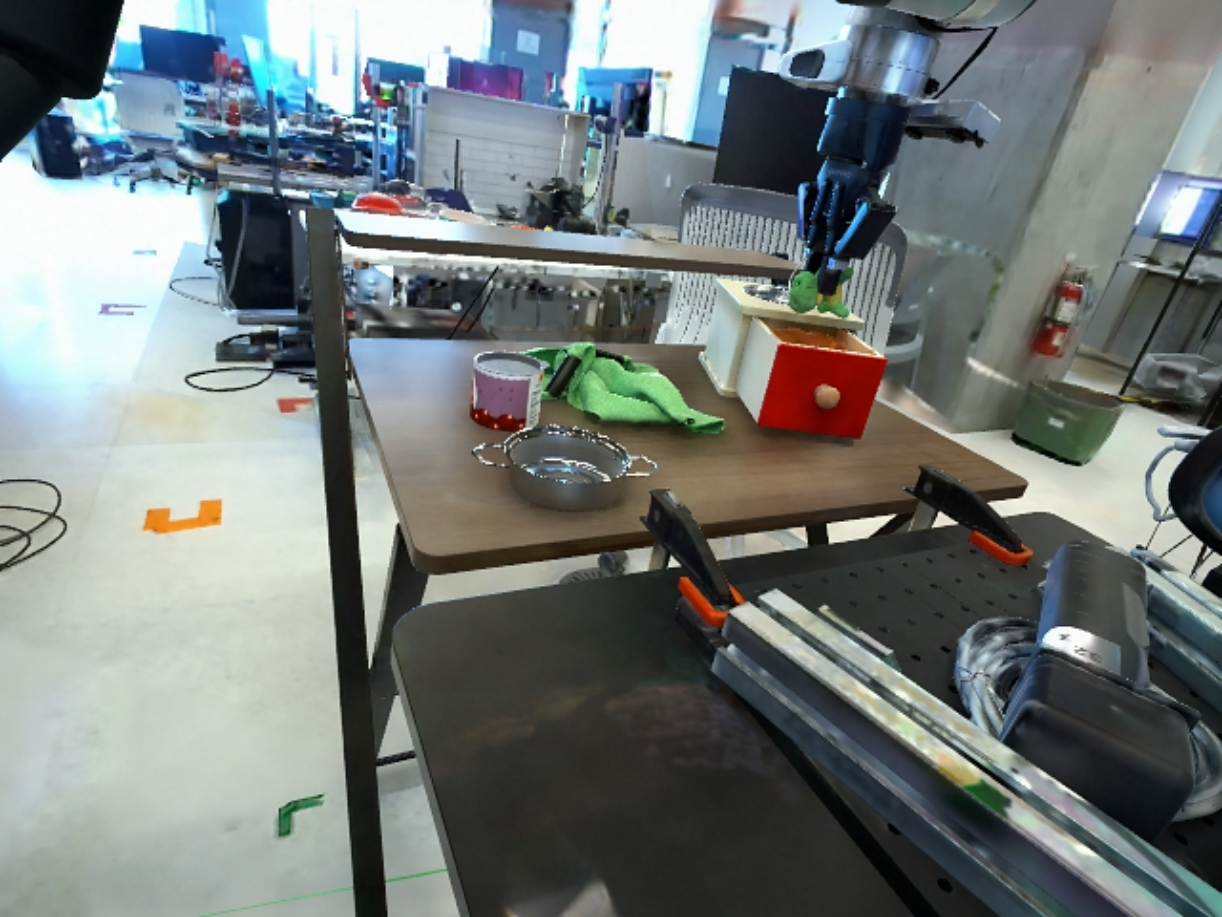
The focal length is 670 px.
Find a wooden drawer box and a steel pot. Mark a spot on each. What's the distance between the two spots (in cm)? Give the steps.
Wooden drawer box: at (818, 384), depth ≈ 68.2 cm
Steel pot: at (545, 453), depth ≈ 57.0 cm
Difference across the image ≈ 27.5 cm
Depth difference = 68.2 − 57.0 = 11.2 cm
Distance = √(difference across the image² + depth difference²) = √(27.5² + 11.2²) = 29.7 cm
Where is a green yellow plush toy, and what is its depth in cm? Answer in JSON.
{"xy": [799, 293], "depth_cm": 68.7}
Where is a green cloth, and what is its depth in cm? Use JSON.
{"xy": [585, 384], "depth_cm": 69.2}
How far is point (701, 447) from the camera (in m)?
0.650
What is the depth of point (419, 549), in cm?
43.3
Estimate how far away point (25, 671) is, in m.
1.135
